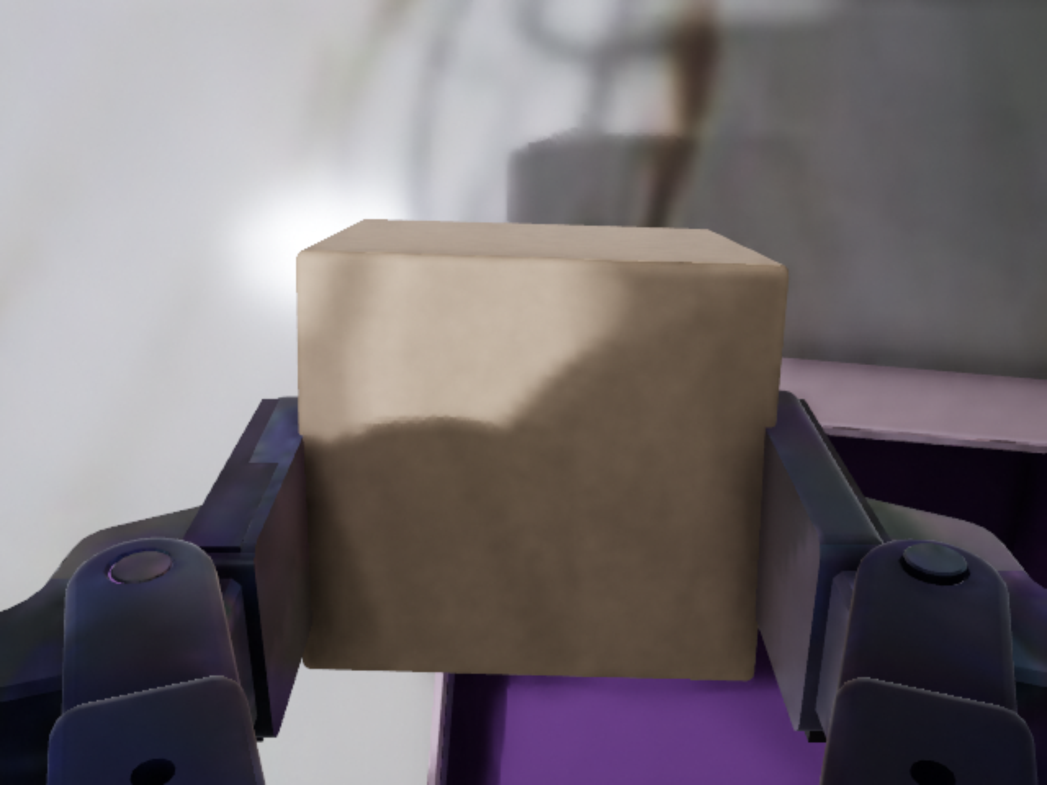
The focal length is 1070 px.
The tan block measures 5.0 centimeters across.
